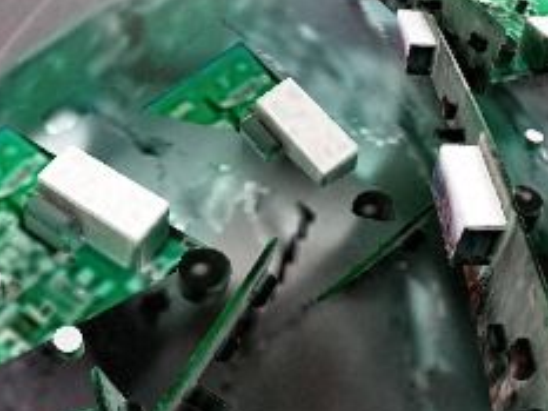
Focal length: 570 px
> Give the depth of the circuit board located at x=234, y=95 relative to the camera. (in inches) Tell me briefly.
6.8 in or so.
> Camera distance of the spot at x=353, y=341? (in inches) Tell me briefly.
Close to 4.8 in.
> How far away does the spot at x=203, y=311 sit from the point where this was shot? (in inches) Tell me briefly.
4.9 in from the camera.
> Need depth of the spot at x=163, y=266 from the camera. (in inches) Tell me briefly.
Roughly 5.2 in.
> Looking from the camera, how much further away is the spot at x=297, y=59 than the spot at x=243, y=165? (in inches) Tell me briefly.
Looks like 1.5 in.
